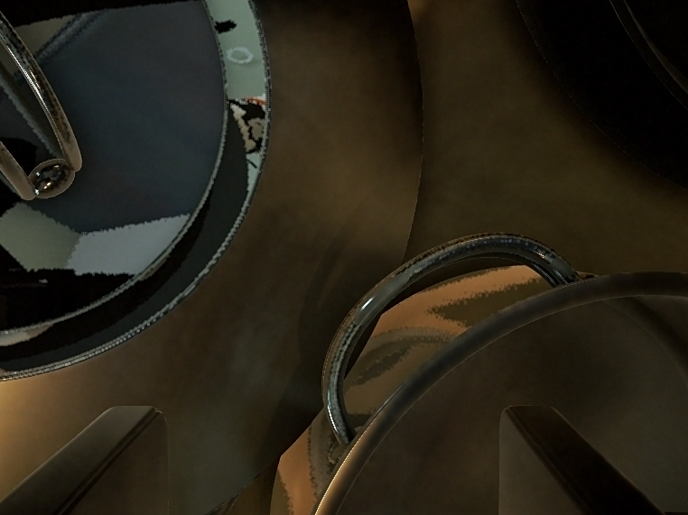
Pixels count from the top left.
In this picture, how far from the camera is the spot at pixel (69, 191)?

Roughly 7.4 inches.

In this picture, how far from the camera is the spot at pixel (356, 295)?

Roughly 9.3 inches.

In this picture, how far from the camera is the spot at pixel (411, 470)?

Roughly 11.3 inches.

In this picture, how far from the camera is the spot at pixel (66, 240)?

Roughly 7.4 inches.

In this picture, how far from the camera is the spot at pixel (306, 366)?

Roughly 9.0 inches.

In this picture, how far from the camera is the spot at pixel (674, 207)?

Roughly 12.0 inches.

